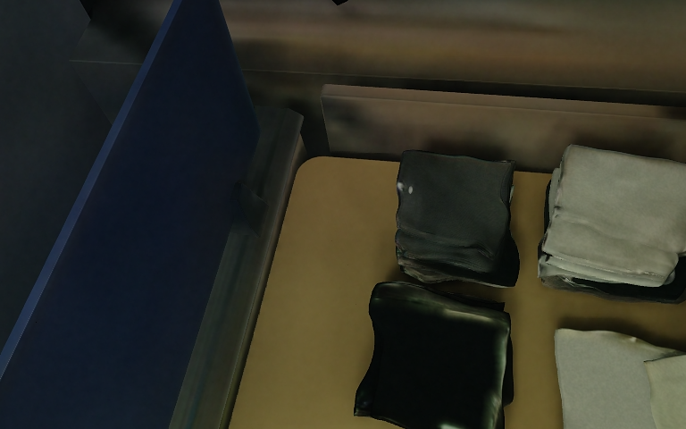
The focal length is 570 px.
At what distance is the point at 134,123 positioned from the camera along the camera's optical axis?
20.15 inches

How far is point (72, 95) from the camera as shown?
1.161 metres

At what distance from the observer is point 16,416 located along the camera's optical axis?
0.401 m

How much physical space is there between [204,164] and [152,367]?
0.773ft

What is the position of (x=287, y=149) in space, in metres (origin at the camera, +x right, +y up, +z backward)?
(-0.088, 0.102, -0.901)

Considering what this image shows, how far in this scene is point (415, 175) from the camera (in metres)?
0.771

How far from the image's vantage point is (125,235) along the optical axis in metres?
0.517

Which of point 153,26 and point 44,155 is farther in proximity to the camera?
point 153,26

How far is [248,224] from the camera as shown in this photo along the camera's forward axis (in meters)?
0.797

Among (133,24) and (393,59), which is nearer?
(393,59)

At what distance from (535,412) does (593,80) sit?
0.579 m

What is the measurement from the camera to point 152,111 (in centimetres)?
54.0

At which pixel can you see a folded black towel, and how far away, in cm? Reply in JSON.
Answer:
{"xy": [447, 379], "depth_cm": 68.2}

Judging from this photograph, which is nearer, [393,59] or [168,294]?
[168,294]

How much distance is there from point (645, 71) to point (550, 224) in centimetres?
45.6

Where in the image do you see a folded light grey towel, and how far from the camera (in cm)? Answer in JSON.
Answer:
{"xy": [606, 222], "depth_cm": 69.4}

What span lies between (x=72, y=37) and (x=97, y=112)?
16.8cm

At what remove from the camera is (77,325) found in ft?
1.509

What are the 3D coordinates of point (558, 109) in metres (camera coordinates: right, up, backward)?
(0.309, 0.150, -0.816)

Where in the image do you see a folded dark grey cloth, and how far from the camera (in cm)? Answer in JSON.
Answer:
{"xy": [439, 224], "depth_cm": 74.4}
